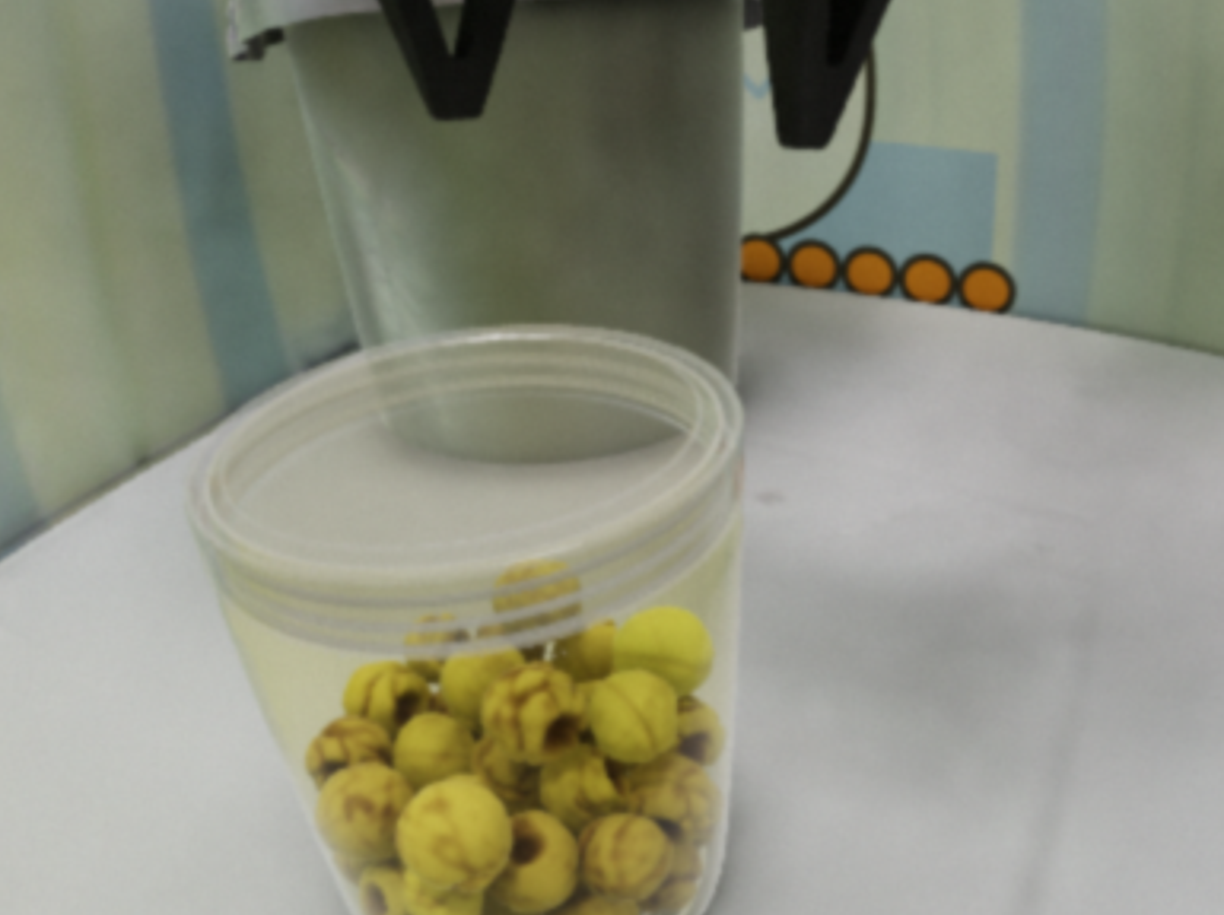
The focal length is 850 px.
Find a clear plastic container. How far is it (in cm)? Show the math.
Position in the image: (418, 513)
Edges: (191, 532), (743, 453)
Size in the image = √((743 - 191)² + (532 - 453)²) = 558 px
Actual size ≈ 8.4 cm
Depth = focal length · actual size / size in the image = 850 · 8.4 / 558 = 12.8 cm
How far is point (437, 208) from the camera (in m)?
0.327
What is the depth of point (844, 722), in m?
0.235
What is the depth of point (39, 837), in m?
0.216
